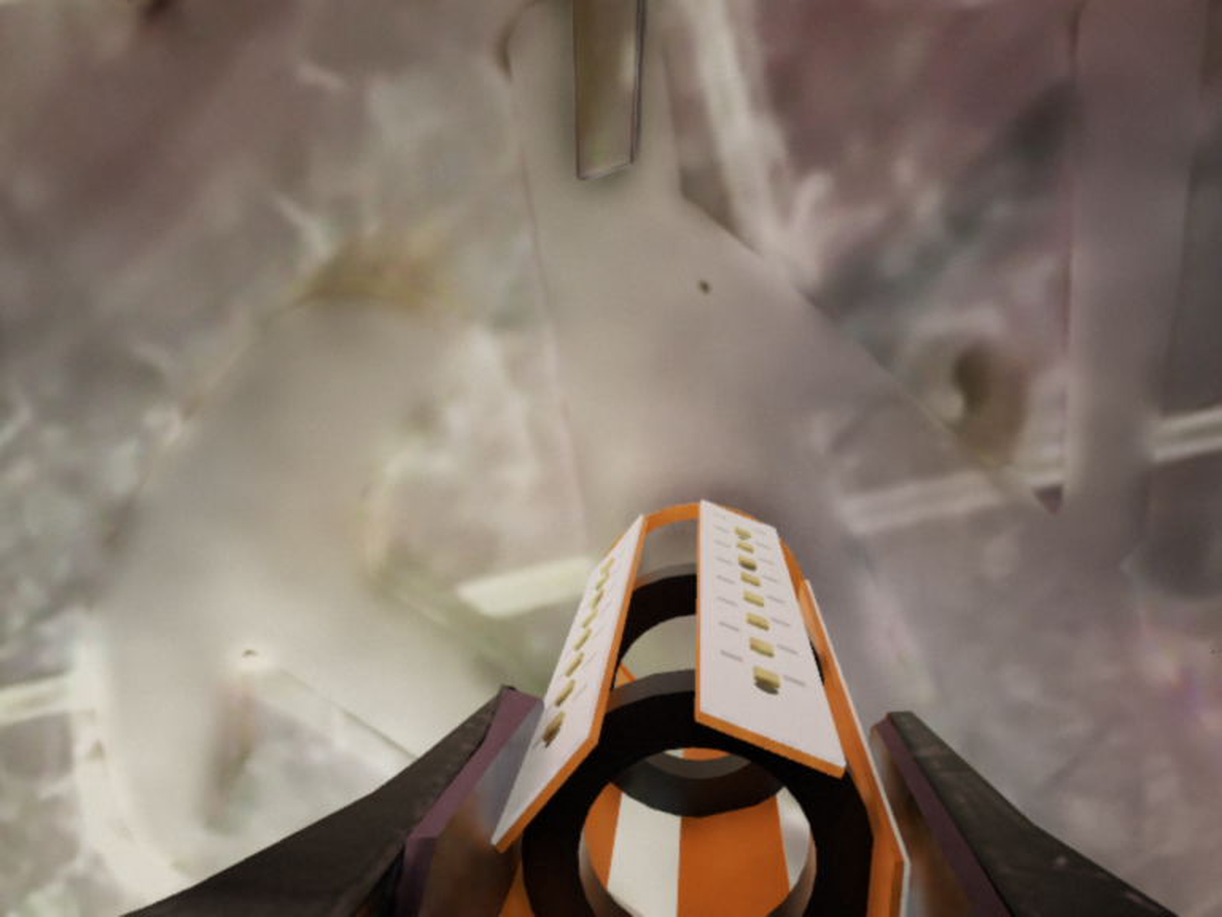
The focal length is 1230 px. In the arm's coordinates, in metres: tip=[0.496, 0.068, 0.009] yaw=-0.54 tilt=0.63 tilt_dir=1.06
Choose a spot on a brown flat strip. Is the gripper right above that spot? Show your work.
Brown flat strip: at (610, 74)
Spot straight below the gripper: (712, 522)
Error right in the picture ≈ -0.022 m
Error up in the picture ≈ 0.084 m
Picture right, in the arm's axes = (cos(yaw), sin(yaw)) = (cos(-0.54), sin(-0.54)) = (0.858, -0.514)
Picture up, in the arm's axes = (-sin(yaw), cos(yaw)) = (0.514, 0.858)
Move = error right · picture right + error up · picture up = -0.022 · (0.858, -0.514) + 0.084 · (0.514, 0.858) = (0.024, 0.083) m
Goal = tip + move = (0.496, 0.068) + (0.024, 0.083) = (0.520, 0.151) m
Distance to move = √(0.024² + 0.083²) = 0.086 m
Lined up (within 0.02 m)? 0.086 ≥ 0.02, so no
